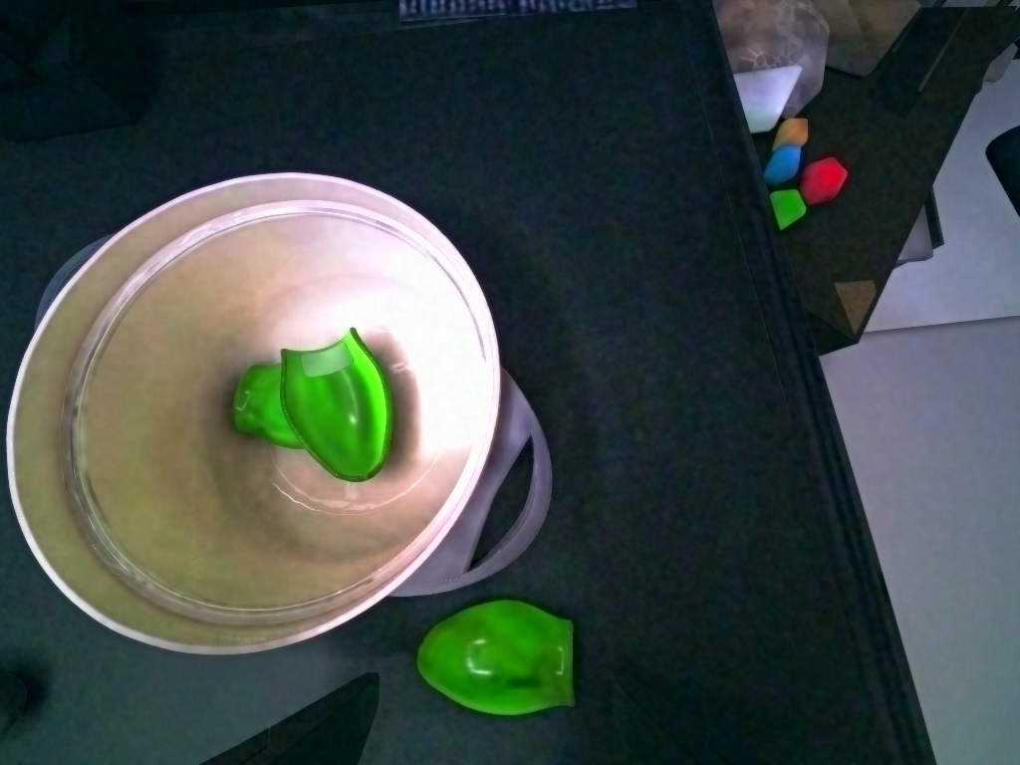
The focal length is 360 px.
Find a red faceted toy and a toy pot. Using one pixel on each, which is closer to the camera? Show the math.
Red faceted toy: at (822, 187), depth ≈ 26.2 cm
Toy pot: at (131, 534), depth ≈ 9.1 cm
Compare the depths: 9.1 < 26.2
Closer: toy pot
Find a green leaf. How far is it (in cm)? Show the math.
Position in the image: (525, 652)
Edge pixels: (416, 659), (572, 655)
Apparent span = √((572 − 416)² + (659 − 655)²) = 156 px
Actual span ≈ 5.3 cm
Depth = focal length × actual span ÷ apparent span = 360 × 5.3 ÷ 156 = 12.2 cm
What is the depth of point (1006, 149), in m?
0.311
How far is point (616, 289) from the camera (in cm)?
15.6
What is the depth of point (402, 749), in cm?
12.0
